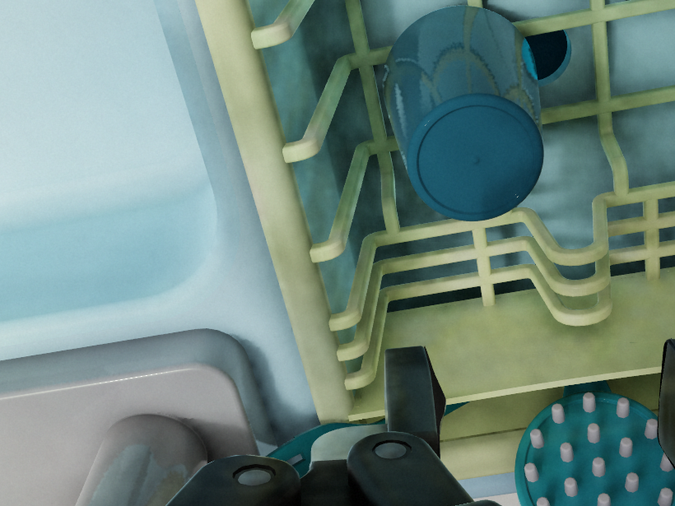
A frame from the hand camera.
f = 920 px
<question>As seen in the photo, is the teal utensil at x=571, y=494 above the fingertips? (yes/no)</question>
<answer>No</answer>
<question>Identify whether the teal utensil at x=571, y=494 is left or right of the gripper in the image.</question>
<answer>Right</answer>
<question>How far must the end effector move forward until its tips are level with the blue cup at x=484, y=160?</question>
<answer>~45 mm</answer>
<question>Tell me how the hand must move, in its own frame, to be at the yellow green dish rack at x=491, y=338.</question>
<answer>Right 1 mm, down 19 mm and forward 72 mm</answer>
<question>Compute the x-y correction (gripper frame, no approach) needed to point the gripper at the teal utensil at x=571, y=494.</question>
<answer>Right 15 mm and down 42 mm</answer>
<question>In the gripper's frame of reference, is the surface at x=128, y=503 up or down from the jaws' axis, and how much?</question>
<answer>Down 32 mm</answer>
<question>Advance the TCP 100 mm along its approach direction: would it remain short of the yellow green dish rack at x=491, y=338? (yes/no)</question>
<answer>No</answer>
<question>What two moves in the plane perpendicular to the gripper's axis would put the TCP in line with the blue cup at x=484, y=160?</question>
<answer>Left 7 mm and up 34 mm</answer>
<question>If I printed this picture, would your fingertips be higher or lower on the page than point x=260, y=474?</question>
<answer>Higher</answer>
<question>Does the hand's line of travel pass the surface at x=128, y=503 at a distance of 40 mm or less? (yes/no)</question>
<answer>No</answer>
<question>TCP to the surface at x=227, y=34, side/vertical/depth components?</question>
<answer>Left 60 mm, up 61 mm and forward 31 mm</answer>
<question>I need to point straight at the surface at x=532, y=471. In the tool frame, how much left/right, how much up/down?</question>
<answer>Right 6 mm and down 39 mm</answer>
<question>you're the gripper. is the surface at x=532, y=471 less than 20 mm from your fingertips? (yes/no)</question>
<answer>No</answer>
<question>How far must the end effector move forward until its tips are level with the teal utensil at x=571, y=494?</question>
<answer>~31 mm</answer>
